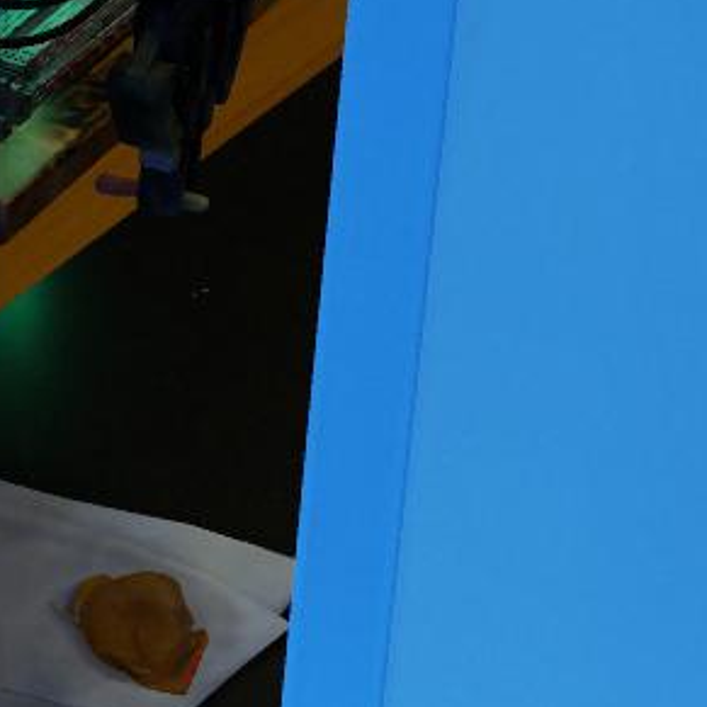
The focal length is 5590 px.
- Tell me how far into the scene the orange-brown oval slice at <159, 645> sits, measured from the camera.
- 2.62 m
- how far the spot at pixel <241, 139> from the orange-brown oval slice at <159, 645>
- 0.53 m
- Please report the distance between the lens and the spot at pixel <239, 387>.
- 2.85 m
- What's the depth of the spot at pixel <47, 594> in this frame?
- 2.66 m
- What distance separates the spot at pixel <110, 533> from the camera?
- 2.71 m
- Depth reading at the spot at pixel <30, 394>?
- 2.82 m
